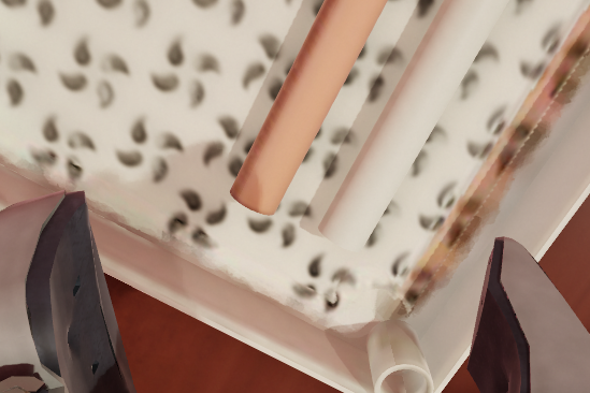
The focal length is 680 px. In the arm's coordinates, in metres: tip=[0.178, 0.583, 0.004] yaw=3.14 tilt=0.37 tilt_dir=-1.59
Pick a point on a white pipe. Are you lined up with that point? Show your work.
White pipe: pixel (412, 102)
Going straight down, the gripper lands at: (299, 152)
Gap right in the image ≈ 0.031 m
Gap up in the image ≈ 0.013 m
Image right, in the arm's axes = (cos(yaw), sin(yaw)) = (cos(3.14), sin(3.14)) = (-1.000, 0.002)
Image up, in the arm's axes = (-sin(yaw), cos(yaw)) = (-0.002, -1.000)
Move = gap right · image right + gap up · image up = 0.031 · (-1.000, 0.002) + 0.013 · (-0.002, -1.000) = (-0.031, -0.013) m
Target = tip + move = (0.178, 0.583) + (-0.031, -0.013) = (0.147, 0.570) m
Length of the move = √((-0.031)² + (-0.013)²) = 0.034 m
Lined up (within 0.02 m)? 0.034 ≥ 0.02, so no
